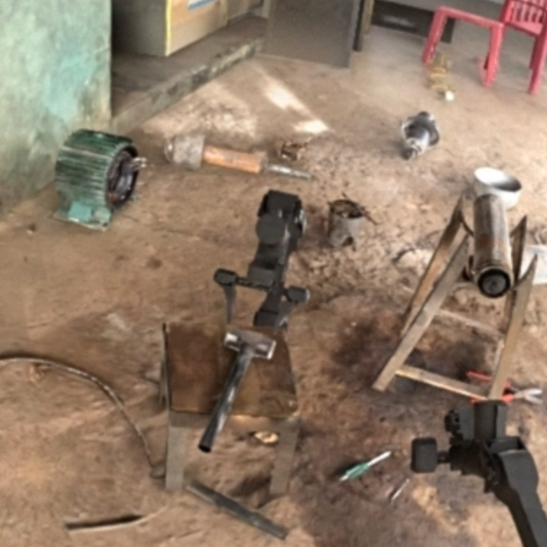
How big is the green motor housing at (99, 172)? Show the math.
Physical size ≈ 33.0 cm
Edges: (88, 227), (107, 133)
Apparent size = √((107 - 88)² + (227 - 133)²) = 96 px
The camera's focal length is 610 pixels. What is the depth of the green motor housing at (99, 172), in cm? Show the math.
Distance from the camera = focal length × physical size / apparent size = 610 × 33.0 / 96 = 209.7 cm
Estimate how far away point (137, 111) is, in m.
2.767
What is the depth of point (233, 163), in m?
2.454
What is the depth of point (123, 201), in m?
2.127
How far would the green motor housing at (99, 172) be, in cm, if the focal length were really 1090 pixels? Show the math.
Distance from the camera = focal length × physical size / apparent size = 1090 × 33.0 / 96 = 374.7 cm
